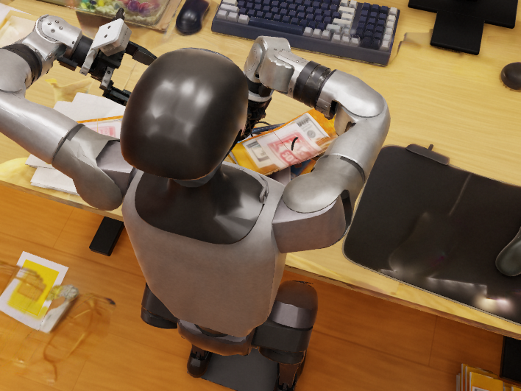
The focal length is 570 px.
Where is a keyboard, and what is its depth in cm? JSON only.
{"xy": [323, 19], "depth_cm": 123.6}
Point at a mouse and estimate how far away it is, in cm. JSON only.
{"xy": [519, 73], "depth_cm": 114.3}
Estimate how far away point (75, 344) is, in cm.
168.8
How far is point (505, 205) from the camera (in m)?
1.02
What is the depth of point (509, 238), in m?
0.99
